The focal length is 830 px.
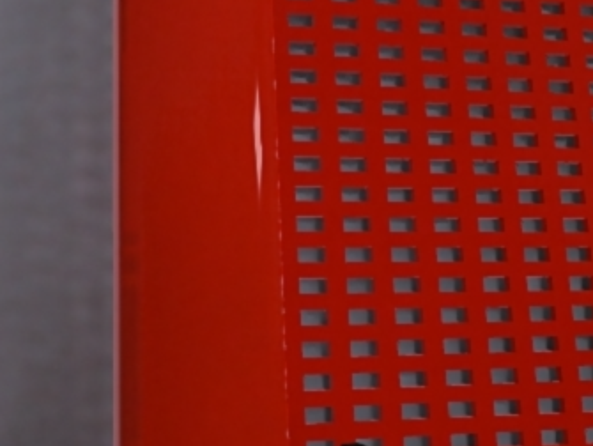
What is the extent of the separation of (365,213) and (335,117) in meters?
0.03

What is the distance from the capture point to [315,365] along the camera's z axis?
7.77 inches

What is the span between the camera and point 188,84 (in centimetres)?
9.2

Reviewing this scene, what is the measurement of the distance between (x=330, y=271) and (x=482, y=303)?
0.04 meters

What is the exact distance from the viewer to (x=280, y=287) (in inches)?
3.62

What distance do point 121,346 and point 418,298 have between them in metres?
0.13

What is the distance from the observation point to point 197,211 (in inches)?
3.55

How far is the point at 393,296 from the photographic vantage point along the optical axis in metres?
0.21

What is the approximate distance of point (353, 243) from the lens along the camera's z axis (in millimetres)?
205

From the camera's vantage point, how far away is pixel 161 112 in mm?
91

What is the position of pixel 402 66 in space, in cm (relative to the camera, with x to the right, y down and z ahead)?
(2.6, -4.0, 21.6)

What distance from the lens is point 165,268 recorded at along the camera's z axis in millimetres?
89

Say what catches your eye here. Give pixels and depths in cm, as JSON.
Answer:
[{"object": "red plastic basket", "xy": [207, 211], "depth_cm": 9.1}]

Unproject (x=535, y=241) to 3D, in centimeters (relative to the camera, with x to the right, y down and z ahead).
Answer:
(5.9, 0.4, 22.1)

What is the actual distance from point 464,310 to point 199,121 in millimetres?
136
